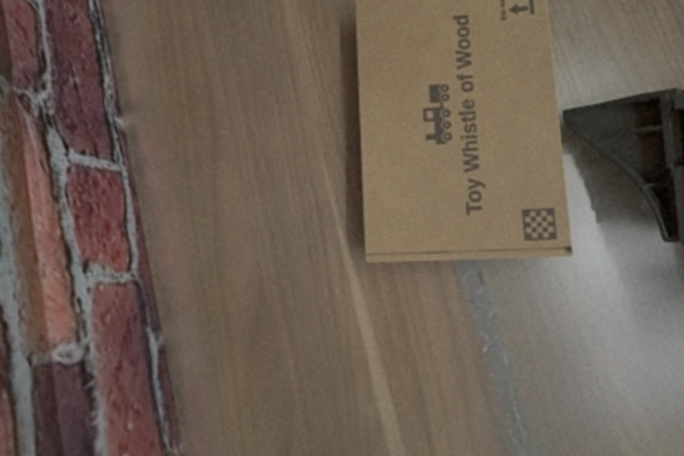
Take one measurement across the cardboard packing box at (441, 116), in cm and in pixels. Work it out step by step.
Real size ≈ 14.3 cm
Endpoints: (359, 121), (558, 111)
Size in the image = √((558 − 359)² + (121 − 111)²) = 199 px
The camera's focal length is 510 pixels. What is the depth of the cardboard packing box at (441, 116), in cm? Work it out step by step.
Distance from the camera = focal length × real size ÷ size in the image = 510 × 14.3 ÷ 199 = 36.6 cm
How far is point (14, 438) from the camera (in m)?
0.283
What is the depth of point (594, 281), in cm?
40.8
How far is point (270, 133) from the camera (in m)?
0.462
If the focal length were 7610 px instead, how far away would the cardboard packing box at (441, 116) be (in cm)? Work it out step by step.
Distance from the camera = focal length × real size ÷ size in the image = 7610 × 14.3 ÷ 199 = 546.8 cm
